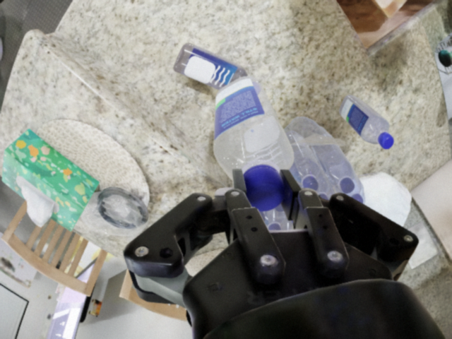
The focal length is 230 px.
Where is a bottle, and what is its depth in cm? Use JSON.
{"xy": [258, 126], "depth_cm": 17.1}
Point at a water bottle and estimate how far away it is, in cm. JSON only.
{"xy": [215, 71], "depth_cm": 41.1}
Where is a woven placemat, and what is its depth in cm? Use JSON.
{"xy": [80, 151], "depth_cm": 44.6}
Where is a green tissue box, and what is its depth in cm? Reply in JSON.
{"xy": [71, 186], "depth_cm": 43.0}
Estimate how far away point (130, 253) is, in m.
0.08
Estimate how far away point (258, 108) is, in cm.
18.7
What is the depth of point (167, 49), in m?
0.44
